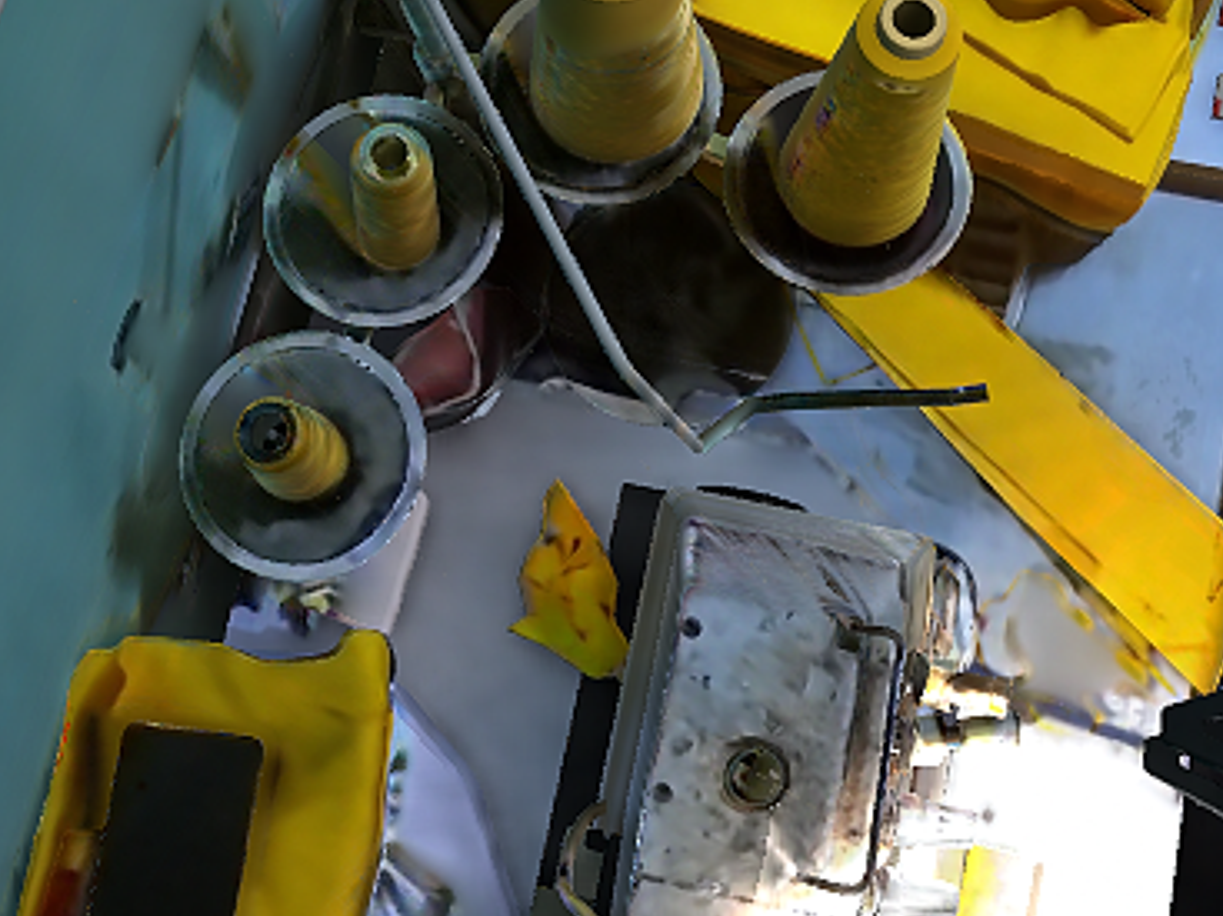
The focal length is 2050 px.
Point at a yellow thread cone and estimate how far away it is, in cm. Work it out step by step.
Pixel: (868, 121)
Endpoints: (816, 83), (939, 144)
Size in the image = √((939 − 816)² + (144 − 83)²) = 137 px
True size ≈ 6.1 cm
Depth = focal length × true size / size in the image = 2050 × 6.1 / 137 = 91.3 cm
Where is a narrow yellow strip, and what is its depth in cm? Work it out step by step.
Pixel: (1028, 434)
Endpoints: (1003, 498), (1092, 405)
Size in the image = √((1092 − 1003)² + (498 − 405)²) = 129 px
True size ≈ 7.0 cm
Depth = focal length × true size / size in the image = 2050 × 7.0 / 129 = 111.2 cm
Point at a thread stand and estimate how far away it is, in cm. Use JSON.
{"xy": [461, 178], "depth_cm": 104.7}
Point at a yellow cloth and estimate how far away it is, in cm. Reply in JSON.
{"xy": [311, 801], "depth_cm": 97.9}
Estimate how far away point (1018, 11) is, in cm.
103.3
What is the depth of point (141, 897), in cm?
96.4
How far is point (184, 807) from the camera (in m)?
0.98
